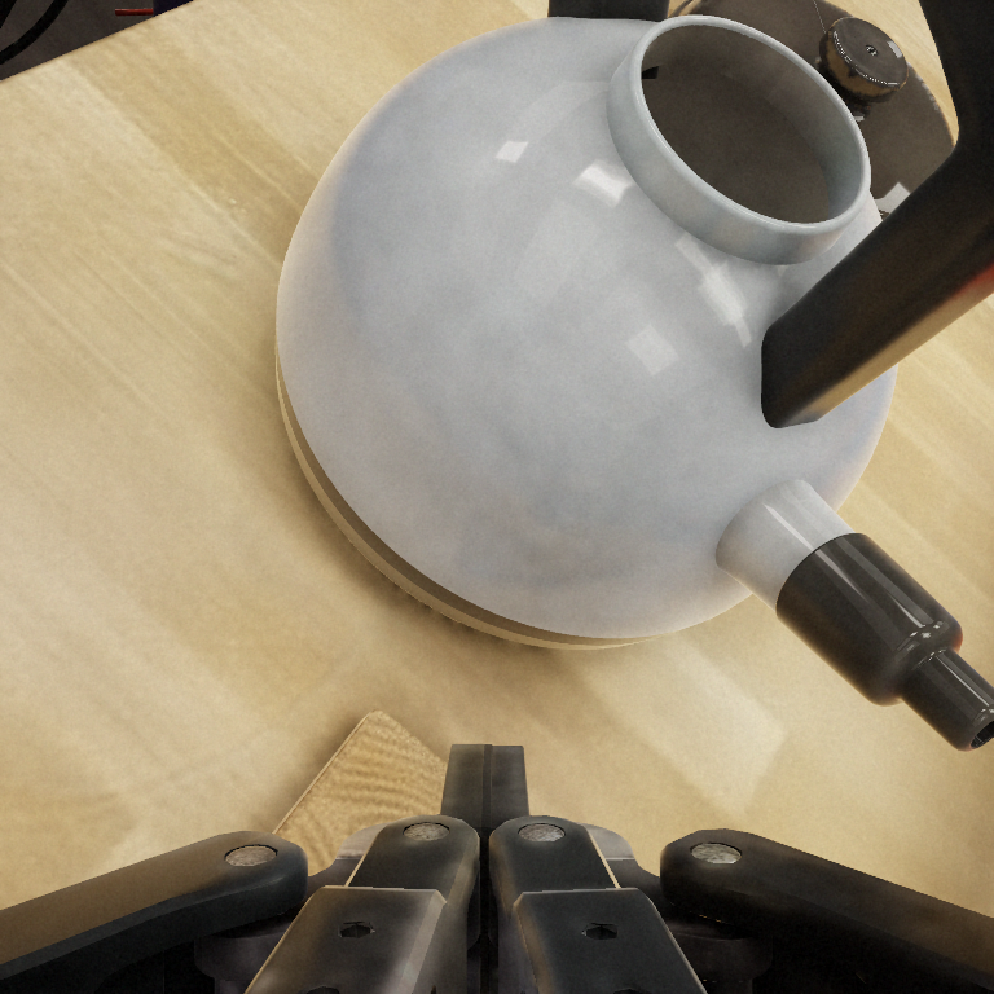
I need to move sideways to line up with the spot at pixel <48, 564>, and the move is 0.086 m to the left.
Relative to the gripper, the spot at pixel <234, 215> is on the left.
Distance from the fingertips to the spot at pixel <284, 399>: 0.096 m.
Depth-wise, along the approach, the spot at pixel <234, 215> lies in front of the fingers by 0.077 m.
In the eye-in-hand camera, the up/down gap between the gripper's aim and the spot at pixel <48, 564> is 0.037 m up.
